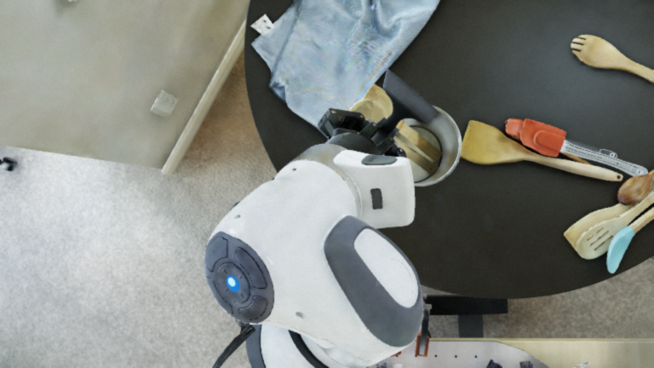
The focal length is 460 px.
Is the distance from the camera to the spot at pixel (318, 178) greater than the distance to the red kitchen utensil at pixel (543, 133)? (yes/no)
no
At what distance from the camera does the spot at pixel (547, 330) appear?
162.0cm
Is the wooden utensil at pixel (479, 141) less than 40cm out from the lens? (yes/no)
no
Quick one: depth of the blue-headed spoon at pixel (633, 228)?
87.8cm
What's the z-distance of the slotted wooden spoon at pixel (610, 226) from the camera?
88.7cm
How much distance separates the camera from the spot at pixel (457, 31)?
95.5cm
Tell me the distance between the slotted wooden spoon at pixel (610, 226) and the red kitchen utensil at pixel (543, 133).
22.1cm
